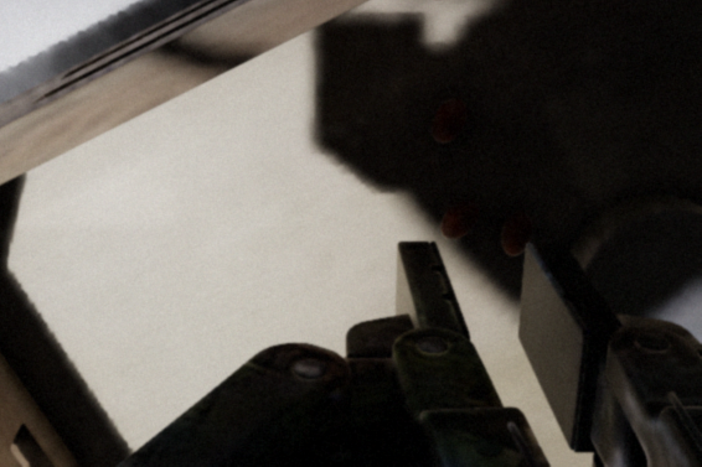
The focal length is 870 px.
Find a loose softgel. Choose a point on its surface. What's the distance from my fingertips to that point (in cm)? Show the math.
Where the fingertips would meet: pixel (476, 290), depth: about 17.0 cm
Loose softgel: pixel (442, 129), depth: about 19.5 cm
Forward = object depth - fingertip depth = 19.5 - 17.0 = 2.5 cm
Right of the fingertips: about -0.3 cm
Down from the fingertips: about -3.3 cm
Distance = sqrt(forward^2 + right^2 + down^2) = sqrt(2.5^2 + (-0.3)^2 + (-3.3)^2) = 4.2 cm
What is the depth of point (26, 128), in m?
0.149
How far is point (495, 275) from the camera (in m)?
0.213
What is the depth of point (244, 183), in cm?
20.5
